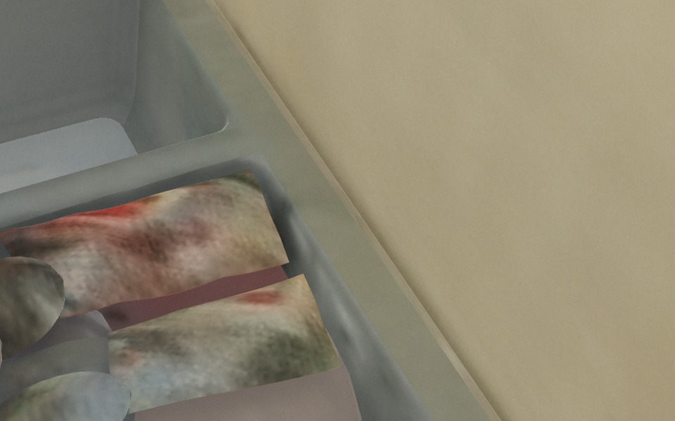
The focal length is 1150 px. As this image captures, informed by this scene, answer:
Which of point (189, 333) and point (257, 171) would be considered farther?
point (257, 171)

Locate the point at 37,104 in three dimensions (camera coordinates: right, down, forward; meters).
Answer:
(-0.128, -0.046, 0.490)

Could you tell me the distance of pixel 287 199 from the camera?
394 mm

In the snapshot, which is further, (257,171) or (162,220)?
(257,171)

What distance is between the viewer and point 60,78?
0.488m

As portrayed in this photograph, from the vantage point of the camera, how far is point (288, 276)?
0.405m

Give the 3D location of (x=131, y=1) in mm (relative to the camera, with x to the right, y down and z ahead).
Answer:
(-85, -87, 475)

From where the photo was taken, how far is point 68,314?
0.335 meters

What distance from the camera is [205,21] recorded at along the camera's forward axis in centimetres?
44.9

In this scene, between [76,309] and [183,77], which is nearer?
[76,309]

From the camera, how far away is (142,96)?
0.495 metres

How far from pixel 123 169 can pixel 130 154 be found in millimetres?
98

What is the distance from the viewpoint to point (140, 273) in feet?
1.144

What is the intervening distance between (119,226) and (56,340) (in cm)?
4.8

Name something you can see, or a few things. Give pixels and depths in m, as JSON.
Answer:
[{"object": "sachet", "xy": [116, 247], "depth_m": 0.352}, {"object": "mottled sachets", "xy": [194, 347], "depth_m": 0.337}]

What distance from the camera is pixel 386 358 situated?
1.168 ft

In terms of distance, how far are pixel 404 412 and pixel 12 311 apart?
0.121 m

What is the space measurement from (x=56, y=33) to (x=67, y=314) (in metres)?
0.176
